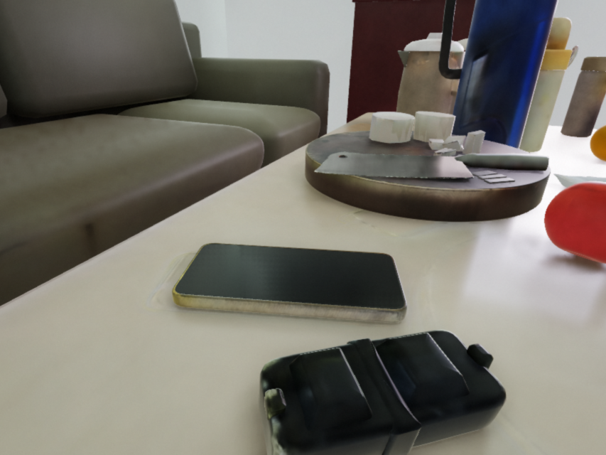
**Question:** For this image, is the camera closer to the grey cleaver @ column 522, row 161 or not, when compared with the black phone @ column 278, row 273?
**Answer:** no

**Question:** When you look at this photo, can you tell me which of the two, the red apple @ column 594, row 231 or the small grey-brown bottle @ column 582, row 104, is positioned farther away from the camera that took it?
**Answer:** small grey-brown bottle

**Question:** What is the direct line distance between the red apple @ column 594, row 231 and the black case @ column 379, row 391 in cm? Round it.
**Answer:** 24

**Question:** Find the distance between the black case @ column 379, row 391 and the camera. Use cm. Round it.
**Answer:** 17

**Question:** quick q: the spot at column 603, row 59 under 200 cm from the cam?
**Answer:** yes

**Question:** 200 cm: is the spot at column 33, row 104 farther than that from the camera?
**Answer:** no

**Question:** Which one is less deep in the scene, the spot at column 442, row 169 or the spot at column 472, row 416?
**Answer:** spot at column 472, row 416

